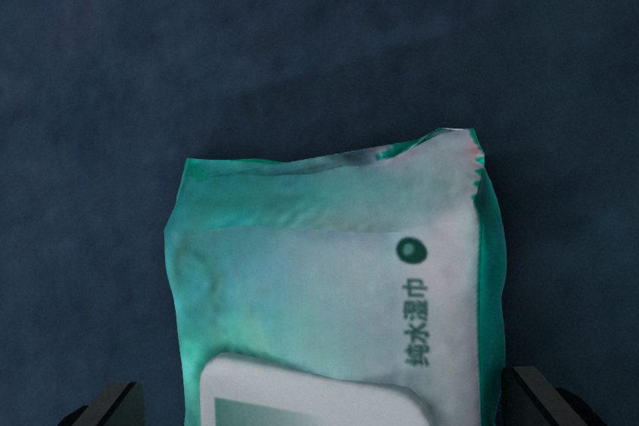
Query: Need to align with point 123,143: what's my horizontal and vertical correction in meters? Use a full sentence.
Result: The planar move that aligns the end effector with point 123,143 is 0.072 m left and 0.063 m up.
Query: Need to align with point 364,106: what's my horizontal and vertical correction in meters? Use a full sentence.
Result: The planar move that aligns the end effector with point 364,106 is 0.013 m right and 0.075 m up.
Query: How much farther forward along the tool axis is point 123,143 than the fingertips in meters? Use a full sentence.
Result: The forward distance from the fingertips along the gripper's axis to point 123,143 is 0.066 m.
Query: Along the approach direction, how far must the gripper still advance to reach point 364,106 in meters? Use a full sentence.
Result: Ignoring sideways offset, point 364,106 is ahead of the fingertips along the approach axis by 0.043 m.
